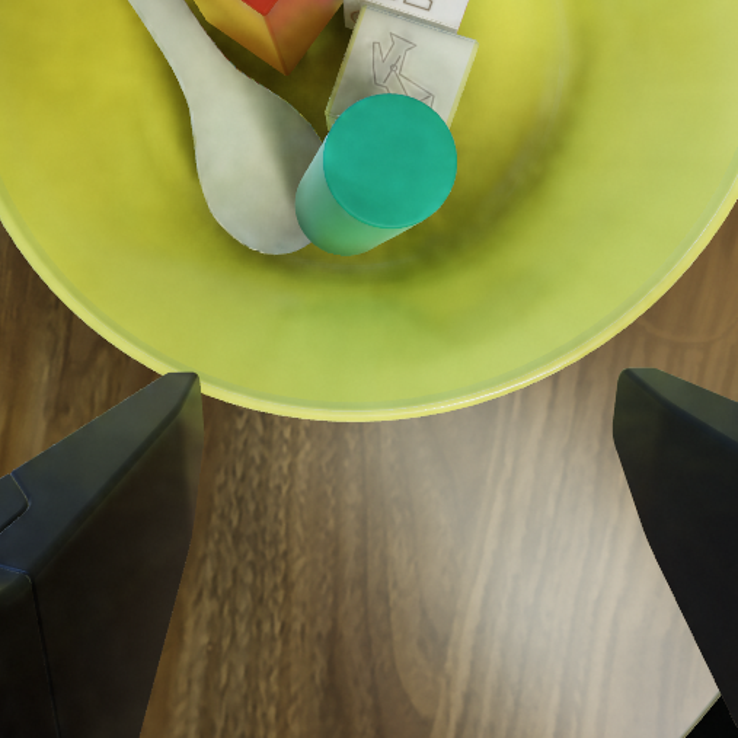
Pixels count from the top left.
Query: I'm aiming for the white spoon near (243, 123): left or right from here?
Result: Left.
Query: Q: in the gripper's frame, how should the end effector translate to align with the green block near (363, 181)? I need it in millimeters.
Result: Left 2 millimetres, up 12 millimetres.
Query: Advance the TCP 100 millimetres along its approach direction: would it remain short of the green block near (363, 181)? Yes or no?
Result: No.
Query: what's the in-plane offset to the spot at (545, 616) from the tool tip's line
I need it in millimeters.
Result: Right 53 millimetres, down 116 millimetres.
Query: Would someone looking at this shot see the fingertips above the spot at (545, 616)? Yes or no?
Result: Yes.
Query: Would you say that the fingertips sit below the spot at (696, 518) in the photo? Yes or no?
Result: No.
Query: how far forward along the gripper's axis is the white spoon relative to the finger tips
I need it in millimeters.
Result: 125 millimetres.
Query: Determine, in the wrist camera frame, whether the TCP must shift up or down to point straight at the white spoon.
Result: Up.
